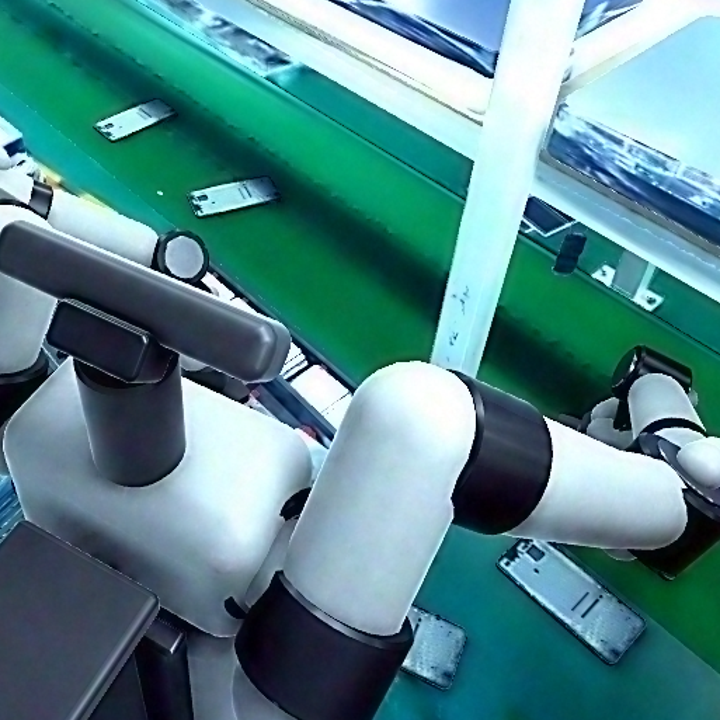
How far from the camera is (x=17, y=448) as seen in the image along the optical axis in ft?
1.775

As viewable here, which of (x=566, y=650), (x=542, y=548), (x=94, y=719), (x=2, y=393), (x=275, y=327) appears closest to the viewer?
(x=275, y=327)

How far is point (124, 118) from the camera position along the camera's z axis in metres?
1.635

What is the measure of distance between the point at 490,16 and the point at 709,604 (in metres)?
0.728

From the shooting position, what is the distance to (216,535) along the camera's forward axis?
51.1 cm

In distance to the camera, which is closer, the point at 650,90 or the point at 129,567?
the point at 129,567

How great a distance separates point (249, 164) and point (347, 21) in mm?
701

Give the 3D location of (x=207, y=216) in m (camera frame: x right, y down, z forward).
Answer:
(-0.271, -0.253, 1.464)

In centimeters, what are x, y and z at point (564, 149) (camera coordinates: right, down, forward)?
(18.7, -19.7, 80.0)

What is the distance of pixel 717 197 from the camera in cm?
72.5

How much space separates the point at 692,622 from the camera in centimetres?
107.6

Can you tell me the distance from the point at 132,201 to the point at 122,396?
1104mm

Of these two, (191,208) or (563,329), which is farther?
(191,208)

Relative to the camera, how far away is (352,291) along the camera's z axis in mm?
1382

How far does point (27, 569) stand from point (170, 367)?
16.7 centimetres

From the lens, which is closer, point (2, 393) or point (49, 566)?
point (49, 566)

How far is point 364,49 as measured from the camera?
912 millimetres

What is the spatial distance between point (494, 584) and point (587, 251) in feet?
2.161

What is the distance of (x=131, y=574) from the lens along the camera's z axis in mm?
575

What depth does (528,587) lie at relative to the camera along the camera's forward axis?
3.510 ft

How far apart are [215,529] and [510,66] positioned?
48.8 centimetres

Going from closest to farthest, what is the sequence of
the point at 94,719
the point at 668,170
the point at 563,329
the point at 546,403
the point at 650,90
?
the point at 94,719 < the point at 668,170 < the point at 650,90 < the point at 546,403 < the point at 563,329

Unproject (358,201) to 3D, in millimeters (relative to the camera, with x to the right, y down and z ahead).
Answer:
(-6, -290, 1537)
